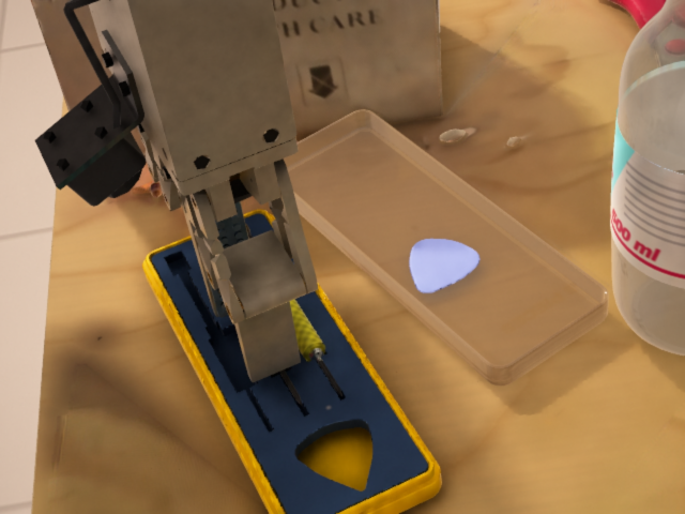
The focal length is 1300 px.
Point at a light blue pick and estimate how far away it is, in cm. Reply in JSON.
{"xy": [429, 265], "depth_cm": 54.9}
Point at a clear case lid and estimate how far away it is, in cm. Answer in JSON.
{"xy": [400, 198], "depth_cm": 58.4}
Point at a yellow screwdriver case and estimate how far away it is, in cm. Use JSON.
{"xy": [211, 391], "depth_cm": 50.6}
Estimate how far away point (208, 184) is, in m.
0.401
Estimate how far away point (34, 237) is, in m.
1.743
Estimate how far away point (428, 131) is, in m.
0.619
